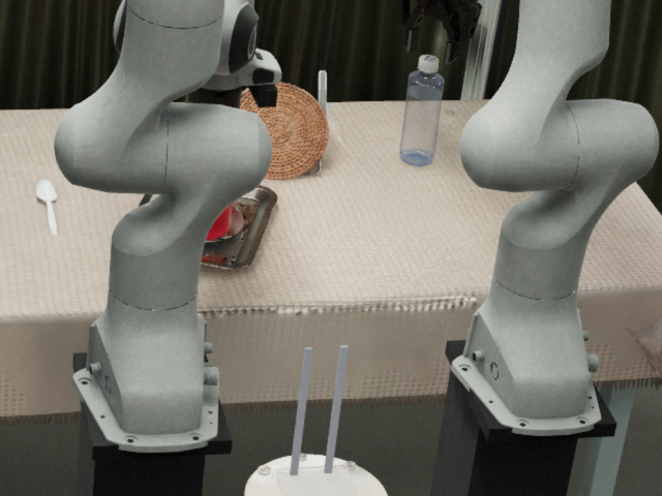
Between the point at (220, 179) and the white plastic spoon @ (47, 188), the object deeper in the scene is the white plastic spoon @ (47, 188).
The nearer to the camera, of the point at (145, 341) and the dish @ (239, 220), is the point at (145, 341).
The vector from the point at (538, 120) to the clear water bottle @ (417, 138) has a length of 0.72 metres.
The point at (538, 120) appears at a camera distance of 2.49 metres.
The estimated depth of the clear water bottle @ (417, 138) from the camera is 3.19 metres.
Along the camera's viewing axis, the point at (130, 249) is 2.46 metres out.
